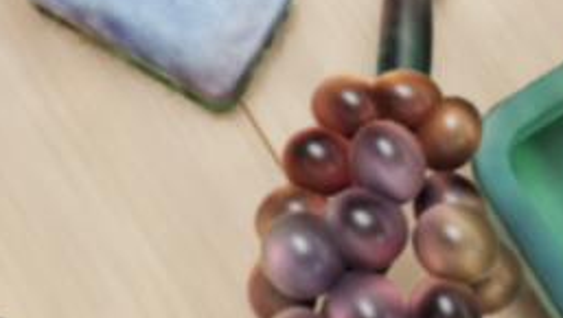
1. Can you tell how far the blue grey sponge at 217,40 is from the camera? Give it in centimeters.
24.0 cm.
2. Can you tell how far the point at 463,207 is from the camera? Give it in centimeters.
12.1 cm.
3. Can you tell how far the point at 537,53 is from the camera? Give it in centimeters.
25.5 cm.
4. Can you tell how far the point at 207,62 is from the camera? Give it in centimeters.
23.9 cm.
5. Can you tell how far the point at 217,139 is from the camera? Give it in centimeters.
25.2 cm.
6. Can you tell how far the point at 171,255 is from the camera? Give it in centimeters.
24.3 cm.
